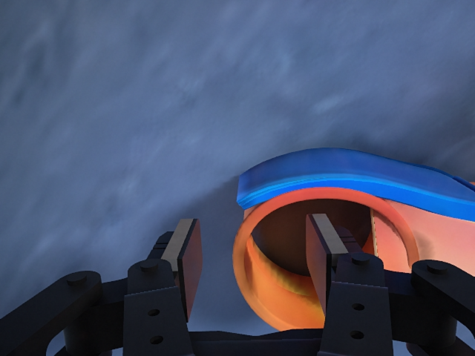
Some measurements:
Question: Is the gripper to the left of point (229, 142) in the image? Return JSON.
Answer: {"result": false}

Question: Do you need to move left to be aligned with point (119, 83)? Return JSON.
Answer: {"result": true}

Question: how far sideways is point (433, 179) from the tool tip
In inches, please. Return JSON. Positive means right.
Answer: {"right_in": 3.3}

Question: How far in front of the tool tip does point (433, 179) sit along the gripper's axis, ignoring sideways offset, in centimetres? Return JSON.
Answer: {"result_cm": 3.9}

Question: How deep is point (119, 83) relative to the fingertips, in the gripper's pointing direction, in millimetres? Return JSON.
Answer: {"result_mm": 68}

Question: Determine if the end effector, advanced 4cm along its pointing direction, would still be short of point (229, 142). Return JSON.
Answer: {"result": true}

